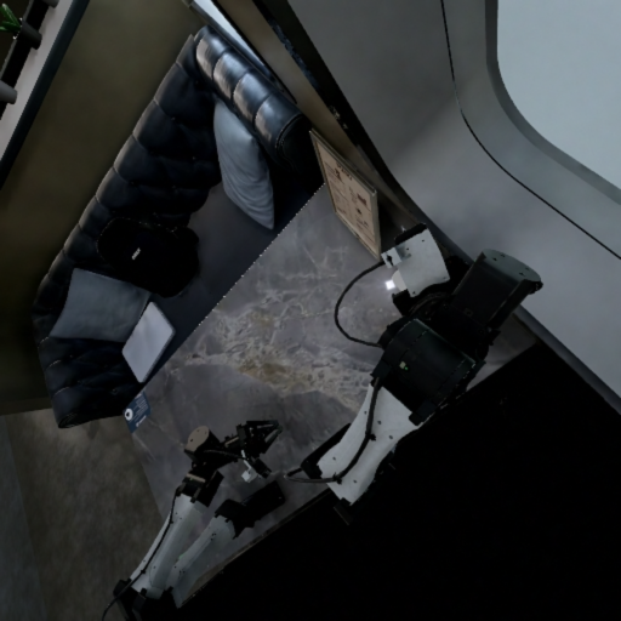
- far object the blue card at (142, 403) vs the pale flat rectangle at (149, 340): pale flat rectangle
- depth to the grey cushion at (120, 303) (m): 1.72
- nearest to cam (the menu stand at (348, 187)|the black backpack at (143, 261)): menu stand
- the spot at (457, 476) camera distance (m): 1.01
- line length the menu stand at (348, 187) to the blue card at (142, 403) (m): 1.19
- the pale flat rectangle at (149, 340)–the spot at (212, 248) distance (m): 0.64
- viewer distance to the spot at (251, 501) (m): 0.96
